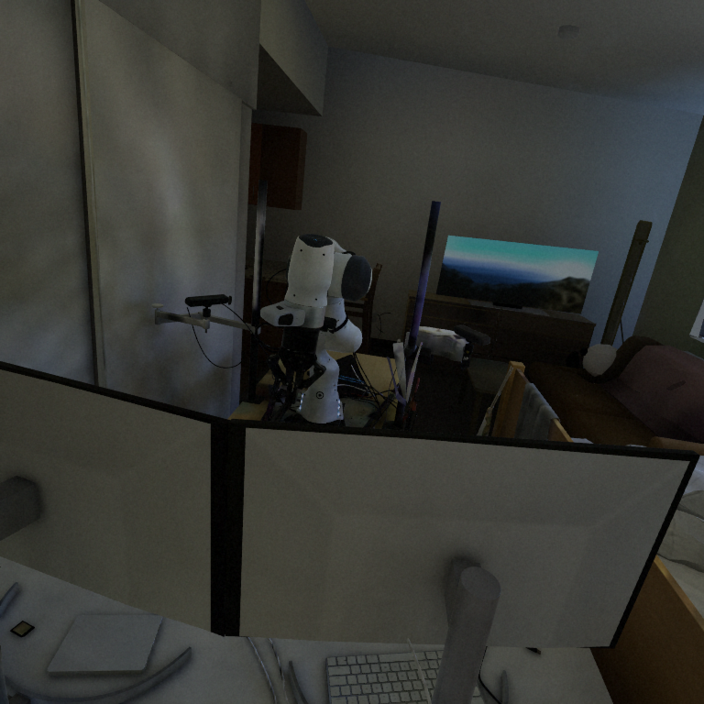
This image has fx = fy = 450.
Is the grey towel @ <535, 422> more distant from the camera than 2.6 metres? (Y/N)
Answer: N
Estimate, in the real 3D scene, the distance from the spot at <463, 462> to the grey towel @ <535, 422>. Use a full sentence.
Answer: The estimated distance from the grey towel @ <535, 422> to the spot at <463, 462> is 1.175 metres.
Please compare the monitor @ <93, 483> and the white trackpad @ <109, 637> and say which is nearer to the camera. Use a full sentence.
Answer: Between the monitor @ <93, 483> and the white trackpad @ <109, 637>, the lens is nearest to the monitor.
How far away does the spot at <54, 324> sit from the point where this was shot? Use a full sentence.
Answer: Looking through the camera, the spot at <54, 324> is about 1.373 metres away.
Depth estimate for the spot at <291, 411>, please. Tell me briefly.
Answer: The camera depth at the spot at <291, 411> is 1.855 metres.
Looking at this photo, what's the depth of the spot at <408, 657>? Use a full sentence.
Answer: From the viewpoint of this photo, the spot at <408, 657> is 0.864 metres away.
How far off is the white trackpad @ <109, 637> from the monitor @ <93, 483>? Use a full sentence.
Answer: Going straight from the monitor @ <93, 483> to the white trackpad @ <109, 637> covers 0.445 metres.
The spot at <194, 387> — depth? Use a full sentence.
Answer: The distance from the camera to the spot at <194, 387> is 2.372 metres.
